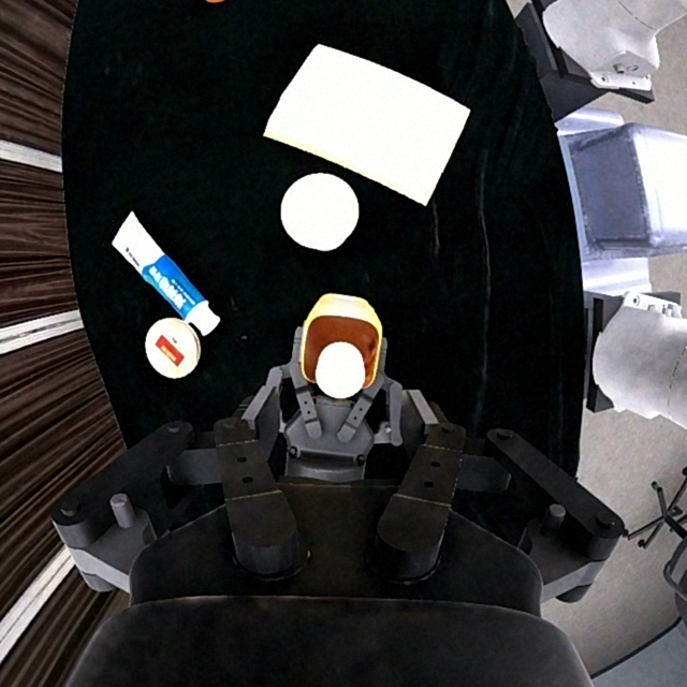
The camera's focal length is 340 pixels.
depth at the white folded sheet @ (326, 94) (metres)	0.336
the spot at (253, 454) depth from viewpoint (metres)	0.082
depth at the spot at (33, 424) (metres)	0.526
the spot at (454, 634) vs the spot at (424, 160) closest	spot at (454, 634)
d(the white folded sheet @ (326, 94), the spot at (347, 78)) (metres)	0.035
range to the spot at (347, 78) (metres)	0.331
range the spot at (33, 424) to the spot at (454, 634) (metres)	0.872
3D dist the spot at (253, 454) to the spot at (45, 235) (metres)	1.007
